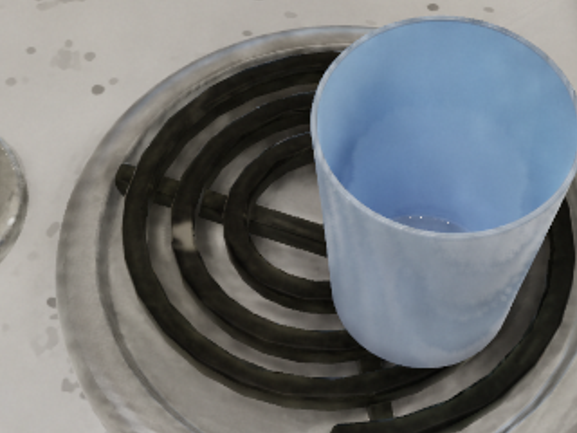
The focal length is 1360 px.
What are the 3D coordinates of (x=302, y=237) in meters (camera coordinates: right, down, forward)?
(0.003, 0.005, 0.317)

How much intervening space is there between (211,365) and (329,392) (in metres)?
0.03

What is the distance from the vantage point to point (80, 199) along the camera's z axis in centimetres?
32.4

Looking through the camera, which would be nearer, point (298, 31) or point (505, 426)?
point (505, 426)

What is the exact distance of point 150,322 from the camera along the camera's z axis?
31.3 centimetres

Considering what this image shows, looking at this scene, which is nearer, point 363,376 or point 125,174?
point 363,376

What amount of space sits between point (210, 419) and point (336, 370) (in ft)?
0.10

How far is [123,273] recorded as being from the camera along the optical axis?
319 millimetres

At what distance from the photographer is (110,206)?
12.79 inches

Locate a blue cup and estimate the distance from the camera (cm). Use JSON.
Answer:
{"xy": [473, 188], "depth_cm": 29.6}

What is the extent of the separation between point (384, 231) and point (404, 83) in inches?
1.75

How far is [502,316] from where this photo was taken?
0.28 meters

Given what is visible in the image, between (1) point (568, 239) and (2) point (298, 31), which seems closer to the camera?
(1) point (568, 239)

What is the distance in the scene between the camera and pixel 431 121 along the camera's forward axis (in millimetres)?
283

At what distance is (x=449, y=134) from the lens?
0.28 m

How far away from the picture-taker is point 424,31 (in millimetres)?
260

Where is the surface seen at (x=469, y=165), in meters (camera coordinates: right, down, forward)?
(0.038, -0.011, 0.291)
